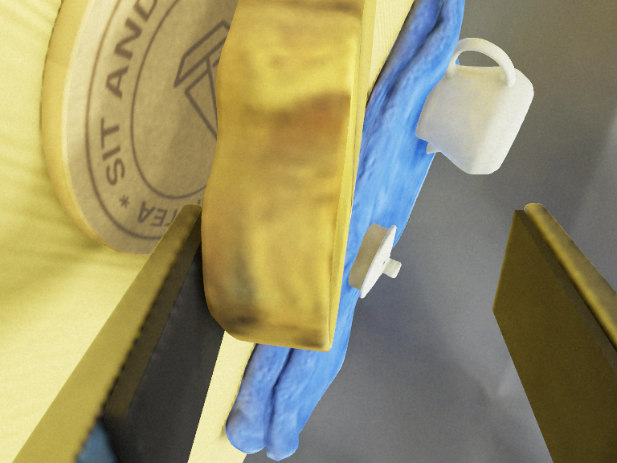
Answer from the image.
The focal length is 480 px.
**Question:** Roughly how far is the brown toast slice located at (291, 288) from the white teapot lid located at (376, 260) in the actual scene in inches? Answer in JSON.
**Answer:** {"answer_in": 10.2}

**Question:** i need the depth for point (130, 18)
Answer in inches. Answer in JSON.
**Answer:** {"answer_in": 3.8}

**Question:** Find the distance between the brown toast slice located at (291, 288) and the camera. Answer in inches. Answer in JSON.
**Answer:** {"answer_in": 3.5}

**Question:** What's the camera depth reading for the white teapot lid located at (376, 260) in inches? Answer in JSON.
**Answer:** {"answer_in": 13.5}

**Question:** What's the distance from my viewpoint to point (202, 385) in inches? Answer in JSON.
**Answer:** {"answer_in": 3.7}

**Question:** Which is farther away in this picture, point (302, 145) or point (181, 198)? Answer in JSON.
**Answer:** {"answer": "point (181, 198)"}

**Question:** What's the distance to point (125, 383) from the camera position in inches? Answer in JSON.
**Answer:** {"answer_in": 2.6}

